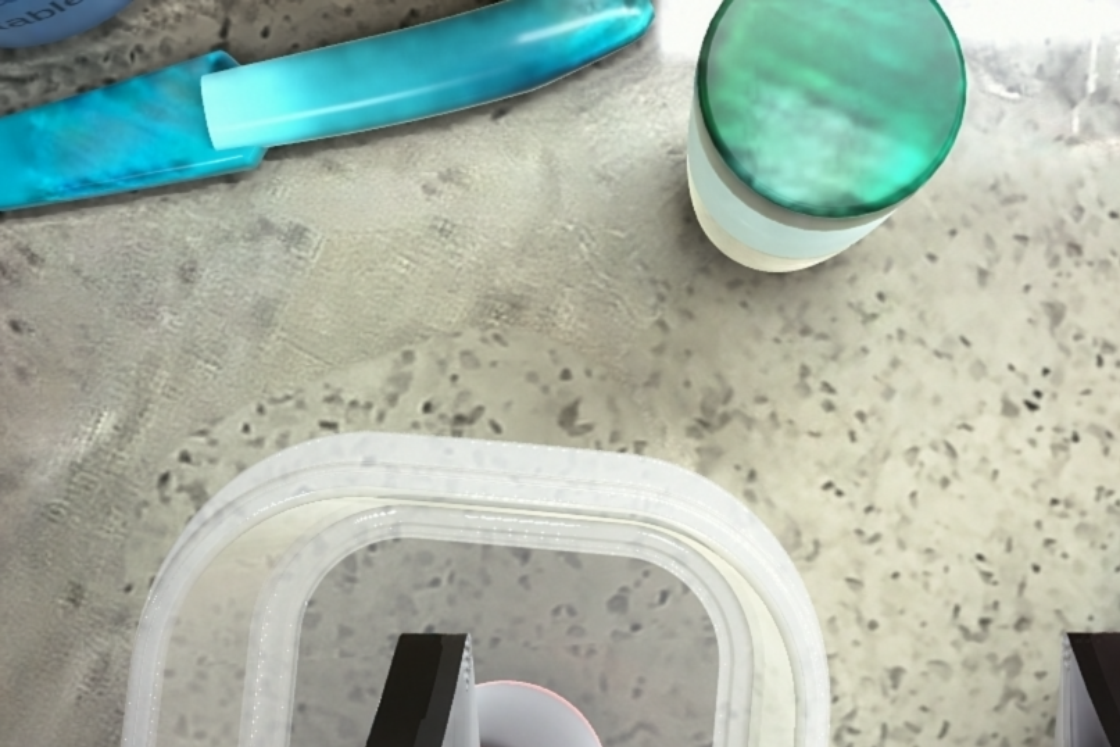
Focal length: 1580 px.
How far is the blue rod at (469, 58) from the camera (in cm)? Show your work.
Physical size ~ 9.8 cm
Edges: (206, 123), (653, 13)
Apparent size = sqrt((653 - 206)**2 + (123 - 13)**2) = 460 px
Distance from the camera = focal length * physical size / apparent size = 1580 * 9.8 / 460 = 33.7 cm
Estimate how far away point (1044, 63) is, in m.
0.354
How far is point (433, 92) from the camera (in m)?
0.337
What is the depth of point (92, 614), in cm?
34.7
